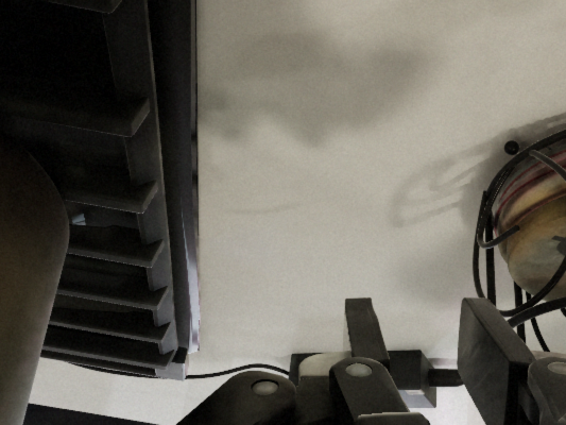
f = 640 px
Q1. How much extra distance from the camera does the spot at (49, 385) have compared with the wire caddy at (525, 310)?
A1. About 20.5 inches further away.

Q2. Is it the case that the spot at (152, 240) is closer to the camera than the spot at (213, 279)?
A2. yep

Q3. how far away is the cast iron grate at (147, 244) from the camera in this shot
A3. 13.3 inches, roughly.

Q4. Determine whether the spot at (179, 21) is positioned farther from the camera than the spot at (87, 267).
A4. nope

Q5. Camera-wise, the spot at (115, 16) or the spot at (212, 244), which is closer?
A5. The spot at (115, 16), by the look of it.

Q6. Could you tell me how far apart the spot at (212, 244) and the cast iron grate at (147, 244) really are?
A6. It's about 2.1 inches.

